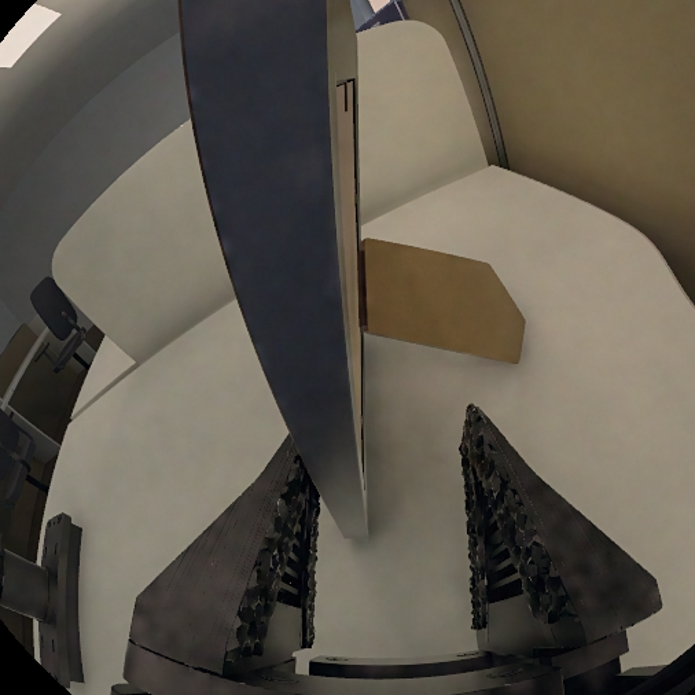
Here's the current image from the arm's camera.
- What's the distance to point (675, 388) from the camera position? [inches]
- Its depth is about 4.3 inches.
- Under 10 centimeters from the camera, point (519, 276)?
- no
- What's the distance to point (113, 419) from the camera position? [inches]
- Point (113, 419) sits about 14.0 inches away.
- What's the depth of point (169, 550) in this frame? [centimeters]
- Maybe 19.1 centimeters.
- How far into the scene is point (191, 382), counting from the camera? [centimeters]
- Looks like 31.5 centimeters.
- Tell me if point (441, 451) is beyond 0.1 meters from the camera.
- yes
